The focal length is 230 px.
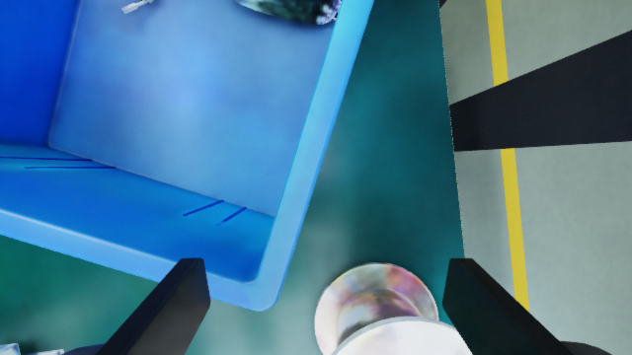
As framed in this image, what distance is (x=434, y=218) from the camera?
30.3cm

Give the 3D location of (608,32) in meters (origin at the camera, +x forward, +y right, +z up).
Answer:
(0.979, 1.230, 0.612)

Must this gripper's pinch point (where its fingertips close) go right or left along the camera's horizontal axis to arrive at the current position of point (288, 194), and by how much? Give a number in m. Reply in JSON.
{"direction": "left", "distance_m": 0.019}

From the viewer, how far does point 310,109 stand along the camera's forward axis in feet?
0.413

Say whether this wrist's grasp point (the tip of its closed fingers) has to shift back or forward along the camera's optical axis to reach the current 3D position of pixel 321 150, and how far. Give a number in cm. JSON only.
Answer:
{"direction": "forward", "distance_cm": 3.1}

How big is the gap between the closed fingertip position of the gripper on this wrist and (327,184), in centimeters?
20.6

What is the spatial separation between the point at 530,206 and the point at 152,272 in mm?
1380

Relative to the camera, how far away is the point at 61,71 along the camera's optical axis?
279 millimetres

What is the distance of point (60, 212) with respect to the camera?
0.146m

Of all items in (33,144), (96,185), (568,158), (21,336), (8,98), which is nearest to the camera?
(96,185)

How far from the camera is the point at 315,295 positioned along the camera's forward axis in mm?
310

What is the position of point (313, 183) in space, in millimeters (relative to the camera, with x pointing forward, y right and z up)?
(129, -1, -4)

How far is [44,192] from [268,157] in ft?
0.606

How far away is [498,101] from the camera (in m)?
0.478

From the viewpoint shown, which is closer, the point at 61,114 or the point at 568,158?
the point at 61,114

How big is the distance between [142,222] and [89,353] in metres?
0.137

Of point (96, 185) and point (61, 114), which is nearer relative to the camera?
point (96, 185)

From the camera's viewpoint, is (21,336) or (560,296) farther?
(560,296)

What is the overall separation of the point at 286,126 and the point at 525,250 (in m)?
1.300

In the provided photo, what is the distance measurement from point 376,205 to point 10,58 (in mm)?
419

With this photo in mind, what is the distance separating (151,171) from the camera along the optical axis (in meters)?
0.289

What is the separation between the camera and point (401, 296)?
28.5 cm

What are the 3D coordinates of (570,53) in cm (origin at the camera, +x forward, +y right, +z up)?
(98.5, 107.5, 52.4)

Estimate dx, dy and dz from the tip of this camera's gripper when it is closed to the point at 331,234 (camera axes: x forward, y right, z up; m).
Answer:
(0.209, 0.016, -0.041)

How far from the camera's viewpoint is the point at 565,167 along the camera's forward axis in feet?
3.345

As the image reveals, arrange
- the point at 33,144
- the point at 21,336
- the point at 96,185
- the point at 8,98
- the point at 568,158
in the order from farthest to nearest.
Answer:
the point at 568,158, the point at 21,336, the point at 33,144, the point at 8,98, the point at 96,185

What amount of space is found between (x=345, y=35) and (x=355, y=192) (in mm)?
205
